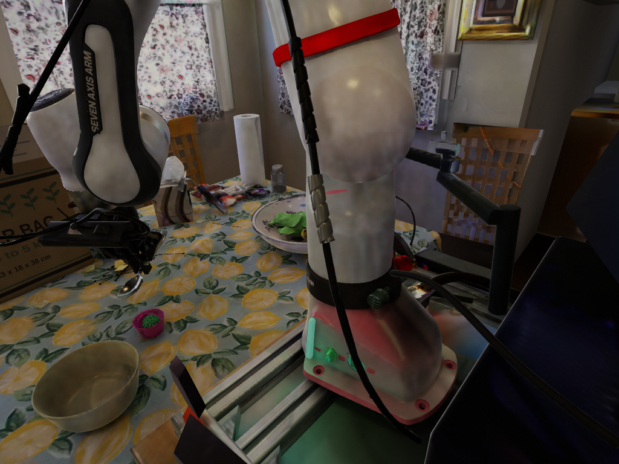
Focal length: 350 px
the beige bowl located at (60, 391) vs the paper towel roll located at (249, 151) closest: the beige bowl
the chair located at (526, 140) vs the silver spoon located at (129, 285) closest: the silver spoon
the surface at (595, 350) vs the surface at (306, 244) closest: the surface at (595, 350)
